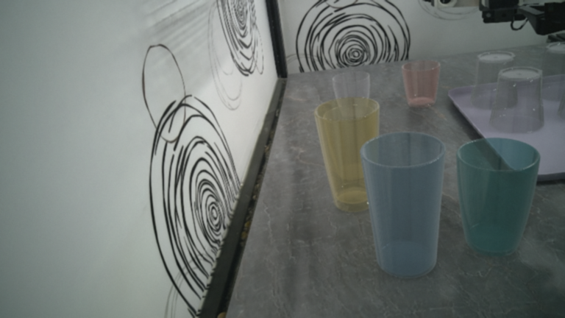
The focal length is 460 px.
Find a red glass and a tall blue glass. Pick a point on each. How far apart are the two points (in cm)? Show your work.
Red glass: at (419, 72), depth ≈ 88.5 cm
Tall blue glass: at (412, 200), depth ≈ 44.7 cm
Gap in the image plane ≈ 24.8 cm
Depth gap = 88.5 − 44.7 = 43.8 cm
Total distance = √(gap in the image plane² + depth gap²) = √(24.8² + 43.8²) = 50.3 cm
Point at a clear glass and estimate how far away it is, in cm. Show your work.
Position in the image: (520, 105)
Opposite edges: (516, 67), (516, 133)
Size in the image = 133 − 67 = 66 px
Real size ≈ 11.3 cm
Depth = focal length × real size ÷ size in the image = 460 × 11.3 ÷ 66 = 78.8 cm
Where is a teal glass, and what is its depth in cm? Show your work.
Position in the image: (496, 197)
Opposite edges: (498, 137), (498, 256)
Size in the image = 256 − 137 = 119 px
Real size ≈ 13.1 cm
Depth = focal length × real size ÷ size in the image = 460 × 13.1 ÷ 119 = 50.6 cm
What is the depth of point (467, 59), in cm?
116.4
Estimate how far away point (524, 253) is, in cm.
50.6
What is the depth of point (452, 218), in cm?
58.3
